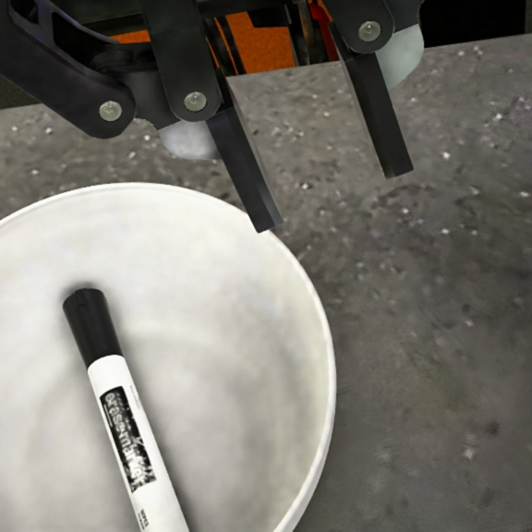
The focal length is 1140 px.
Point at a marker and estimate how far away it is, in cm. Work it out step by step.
Pixel: (155, 515)
Edges: (115, 455), (155, 441)
Size in pixels = √((155 - 115)² + (455 - 441)²) = 42 px
Actual size ≈ 1.6 cm
Distance from the camera = focal length · actual size / size in pixels = 1140 · 1.6 / 42 = 43.4 cm
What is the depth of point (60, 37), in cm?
26.8
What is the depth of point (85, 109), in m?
0.26
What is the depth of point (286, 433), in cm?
43.4
